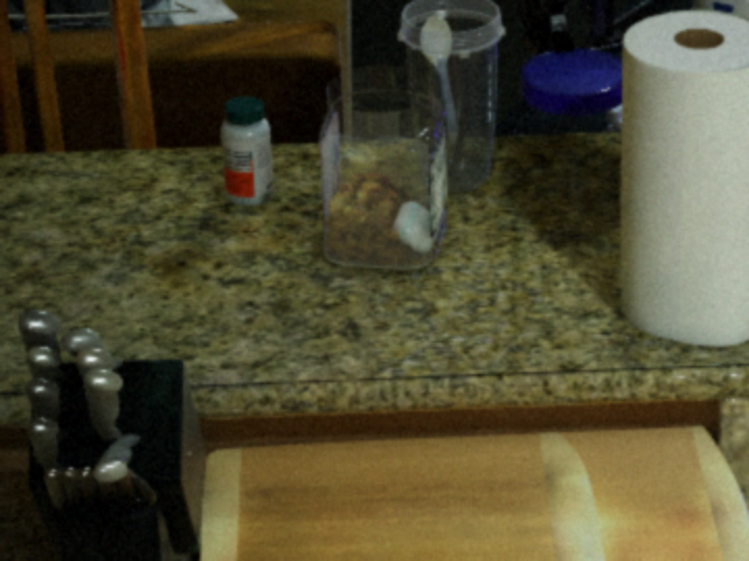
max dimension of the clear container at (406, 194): 0.20 meters
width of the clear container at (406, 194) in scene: 0.13 meters
